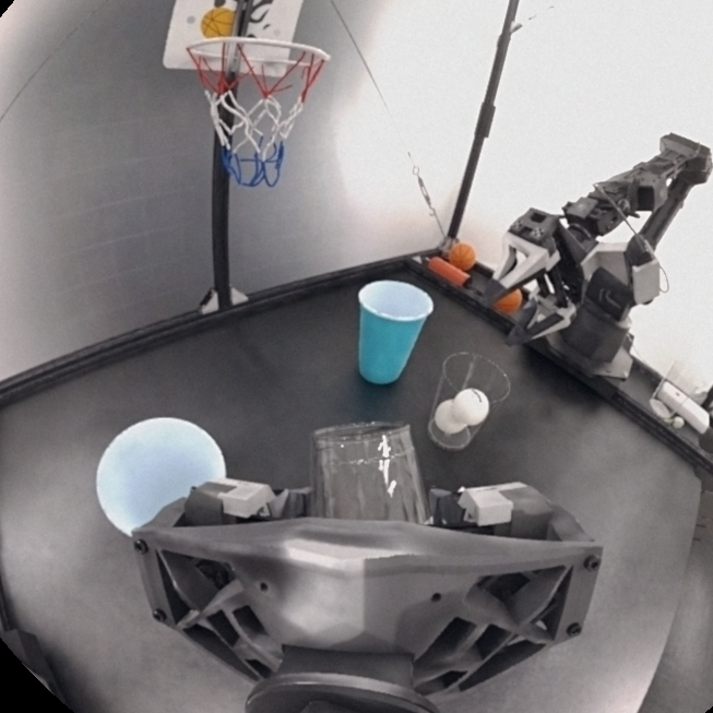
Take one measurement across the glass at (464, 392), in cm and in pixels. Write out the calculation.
True size: about 11.4 cm
Opposite edges: (430, 437), (490, 360)
Apparent size = sqrt((490 - 430)^2 + (437 - 360)^2) = 98 px
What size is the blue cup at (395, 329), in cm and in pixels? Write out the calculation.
True size: about 12.7 cm
Opposite edges: (395, 281), (395, 378)
Apparent size = 378 - 281 = 97 px
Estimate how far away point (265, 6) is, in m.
0.262
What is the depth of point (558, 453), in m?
0.399
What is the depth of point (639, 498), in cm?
34.3
